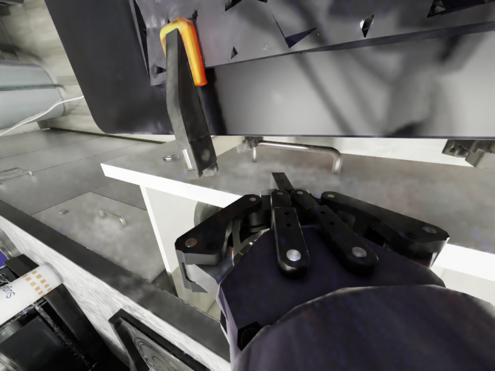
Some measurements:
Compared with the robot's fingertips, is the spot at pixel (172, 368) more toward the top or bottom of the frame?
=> bottom
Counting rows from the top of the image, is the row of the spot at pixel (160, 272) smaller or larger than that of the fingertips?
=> larger
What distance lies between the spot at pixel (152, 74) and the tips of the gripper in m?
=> 0.142 m
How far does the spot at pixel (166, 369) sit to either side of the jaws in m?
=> left 0.181 m
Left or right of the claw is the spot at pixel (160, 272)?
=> left
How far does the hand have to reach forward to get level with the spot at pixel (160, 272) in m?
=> 0.142 m
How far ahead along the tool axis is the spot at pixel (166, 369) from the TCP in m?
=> 0.034 m
